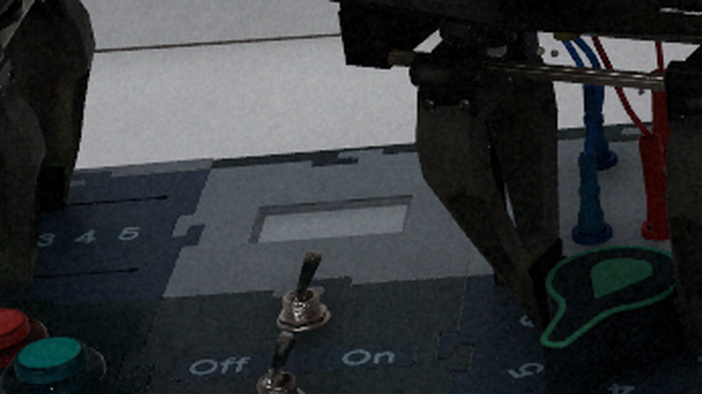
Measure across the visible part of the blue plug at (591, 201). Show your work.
Physical span ≈ 2.6 cm
Opposite edges: (591, 154), (591, 233)
Span in pixels = 233 - 154 = 79 px
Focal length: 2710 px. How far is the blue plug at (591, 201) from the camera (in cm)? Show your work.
Depth = focal length * physical span / span in pixels = 2710 * 2.6 / 79 = 89.2 cm
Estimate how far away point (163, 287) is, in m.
0.89
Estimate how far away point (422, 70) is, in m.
0.78
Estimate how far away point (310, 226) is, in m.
0.92
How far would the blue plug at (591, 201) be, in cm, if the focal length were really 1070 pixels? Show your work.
Depth = focal length * physical span / span in pixels = 1070 * 2.6 / 79 = 35.2 cm
